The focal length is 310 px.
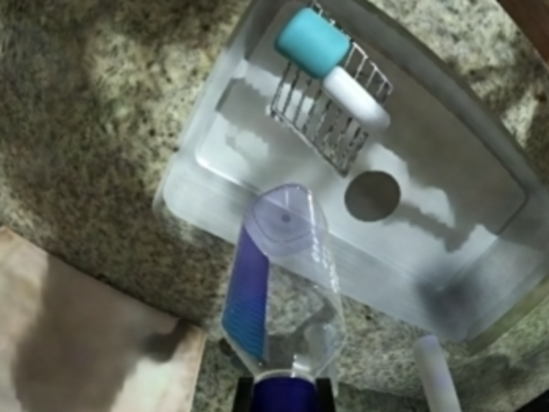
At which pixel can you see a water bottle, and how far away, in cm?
(290, 255), 16.4 cm

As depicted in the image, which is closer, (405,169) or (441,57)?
(441,57)

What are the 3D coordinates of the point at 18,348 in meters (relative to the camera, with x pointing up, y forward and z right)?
(-0.163, 0.258, -0.319)

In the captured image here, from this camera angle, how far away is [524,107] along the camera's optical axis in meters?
0.254

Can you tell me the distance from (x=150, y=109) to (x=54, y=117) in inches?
5.11

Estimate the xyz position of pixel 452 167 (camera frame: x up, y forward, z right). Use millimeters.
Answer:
(80, 521, 337)

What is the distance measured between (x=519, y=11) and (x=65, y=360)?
5.481 feet

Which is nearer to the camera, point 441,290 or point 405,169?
point 405,169

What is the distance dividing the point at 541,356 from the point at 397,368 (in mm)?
451

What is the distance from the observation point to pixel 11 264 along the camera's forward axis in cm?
33.2

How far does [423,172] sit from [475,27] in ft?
1.112

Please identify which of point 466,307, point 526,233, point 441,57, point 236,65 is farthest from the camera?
point 466,307

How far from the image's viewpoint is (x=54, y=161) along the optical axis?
0.314 m

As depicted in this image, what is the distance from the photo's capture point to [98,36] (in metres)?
0.246

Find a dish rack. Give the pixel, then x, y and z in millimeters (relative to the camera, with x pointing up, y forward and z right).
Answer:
[340, 172], at (39, 348, 75)

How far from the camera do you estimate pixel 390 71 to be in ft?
1.470

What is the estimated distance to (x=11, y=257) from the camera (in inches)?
13.40

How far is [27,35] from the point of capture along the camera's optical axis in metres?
0.236

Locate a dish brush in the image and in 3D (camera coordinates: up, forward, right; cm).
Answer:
(313, 57), at (12.7, 24.2, 3.2)

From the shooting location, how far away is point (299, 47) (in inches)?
9.42
